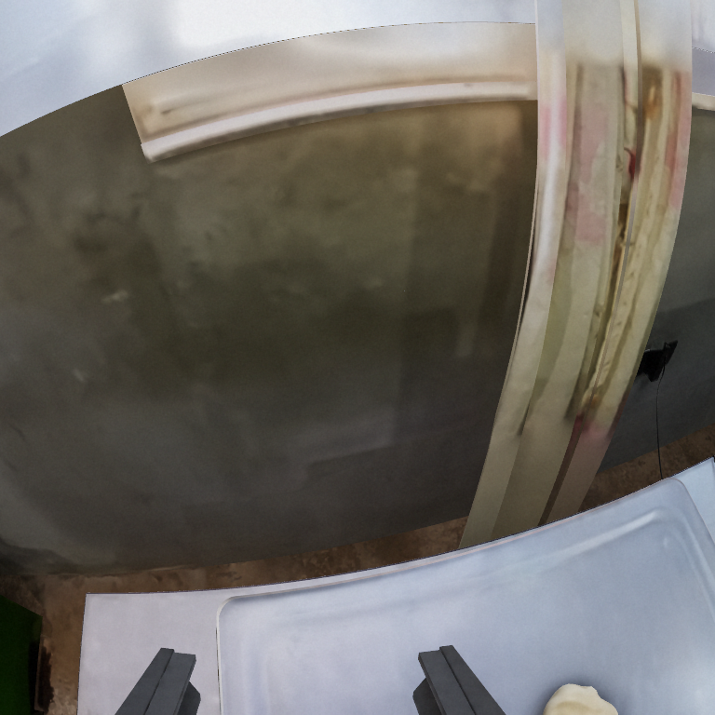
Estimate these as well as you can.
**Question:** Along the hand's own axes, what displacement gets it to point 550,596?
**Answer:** right 14.5 cm, down 2.8 cm, forward 7.7 cm

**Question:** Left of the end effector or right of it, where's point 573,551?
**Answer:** right

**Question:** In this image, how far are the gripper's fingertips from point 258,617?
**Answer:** roughly 11.6 cm

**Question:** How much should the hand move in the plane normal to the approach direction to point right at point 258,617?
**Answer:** left 2.7 cm, down 4.1 cm

